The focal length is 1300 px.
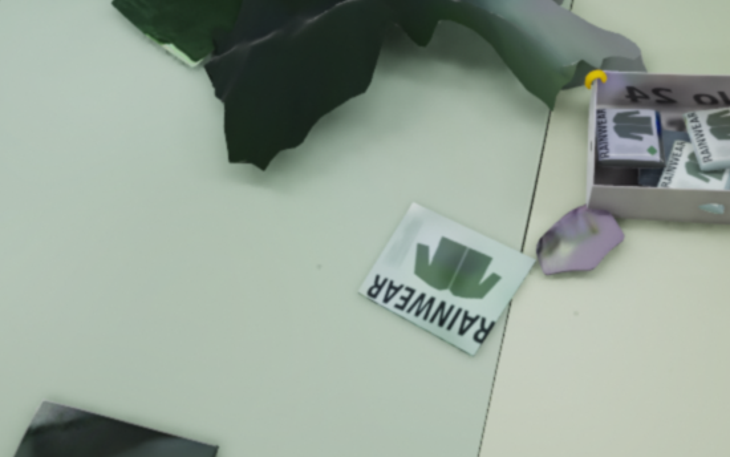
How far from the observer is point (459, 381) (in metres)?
2.325

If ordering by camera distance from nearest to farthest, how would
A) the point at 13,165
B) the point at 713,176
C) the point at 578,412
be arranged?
the point at 578,412, the point at 713,176, the point at 13,165

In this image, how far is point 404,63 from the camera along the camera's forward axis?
8.859 feet

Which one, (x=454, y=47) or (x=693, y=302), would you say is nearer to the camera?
(x=693, y=302)

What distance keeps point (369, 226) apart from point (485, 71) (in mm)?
439

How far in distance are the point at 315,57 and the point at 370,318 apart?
1.791 ft

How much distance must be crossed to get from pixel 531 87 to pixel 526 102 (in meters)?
0.100

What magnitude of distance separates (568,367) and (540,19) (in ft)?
2.455

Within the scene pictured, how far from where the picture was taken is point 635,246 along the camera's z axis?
8.061 ft

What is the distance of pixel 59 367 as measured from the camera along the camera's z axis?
2.367 meters

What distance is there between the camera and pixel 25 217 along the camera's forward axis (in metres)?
2.536

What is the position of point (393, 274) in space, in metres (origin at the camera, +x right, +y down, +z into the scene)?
(0.054, 0.086, 2.435)

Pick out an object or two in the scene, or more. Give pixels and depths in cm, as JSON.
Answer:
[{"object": "dark rain jacket", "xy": [323, 56], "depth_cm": 257.9}, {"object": "rainwear pack", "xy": [619, 128], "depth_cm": 248.1}, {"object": "white printed card", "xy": [470, 280], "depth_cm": 242.2}]

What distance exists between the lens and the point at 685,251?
244.7 centimetres

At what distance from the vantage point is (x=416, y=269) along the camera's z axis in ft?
8.002

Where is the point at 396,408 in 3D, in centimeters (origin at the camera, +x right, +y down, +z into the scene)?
(5.5, 31.9, 230.3)

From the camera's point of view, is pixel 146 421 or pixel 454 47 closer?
pixel 146 421

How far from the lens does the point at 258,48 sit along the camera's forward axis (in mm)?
2611
